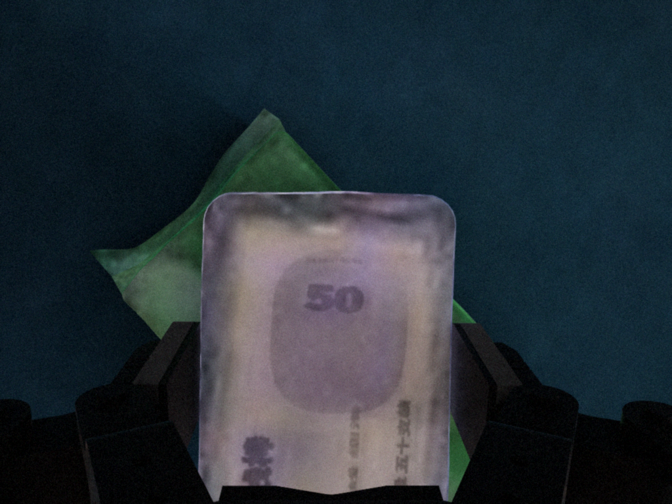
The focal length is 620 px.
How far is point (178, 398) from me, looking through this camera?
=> 12.6 centimeters
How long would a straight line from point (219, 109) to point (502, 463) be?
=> 16.3 centimeters
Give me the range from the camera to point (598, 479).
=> 10.5 centimeters
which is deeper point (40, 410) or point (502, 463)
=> point (40, 410)
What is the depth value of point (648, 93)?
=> 21.5 centimeters
